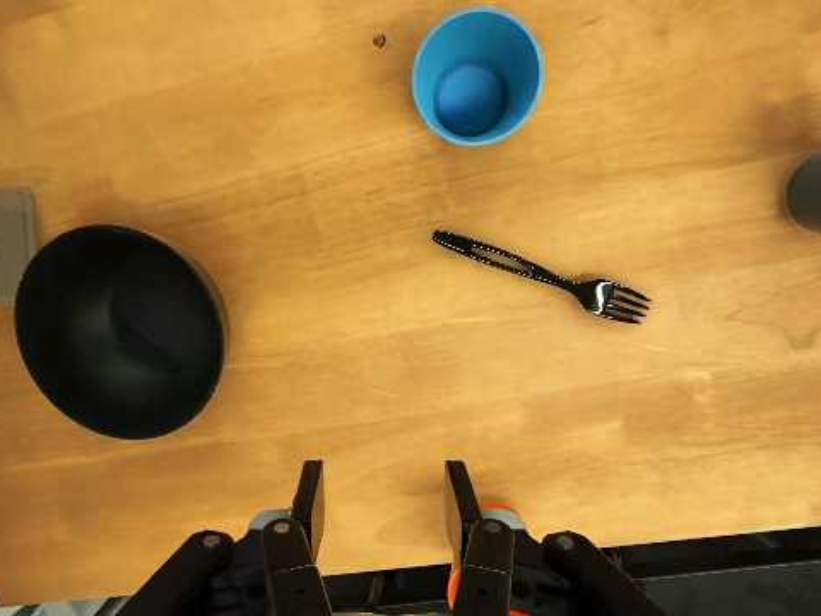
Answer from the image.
Question: In this picture, the blue cup @ (484,74) is left of the gripper or right?
Answer: right

Question: Which horizontal and vertical shift centers the end effector on the black utensil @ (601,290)?
Answer: 6.7 inches right; 1.2 inches up

Question: How much does the wrist need to advance for the fingertips to be even with the black bowl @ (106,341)?
Answer: 10.9 inches

Question: From the fingertips, how far forward (along the gripper axis) is the blue cup @ (484,74)?
Answer: 9.6 inches

Question: Could you say whether the spot at (573,334) or the spot at (91,36) is closer to the end effector tips?
Answer: the spot at (573,334)

Question: Looking at the image, how far left or right of the fingertips is the black bowl?
Answer: 9.5 inches left

Question: Say the move that gets the fingers lined up with the spot at (187,534).
Answer: 7.3 inches left; 8.9 inches down

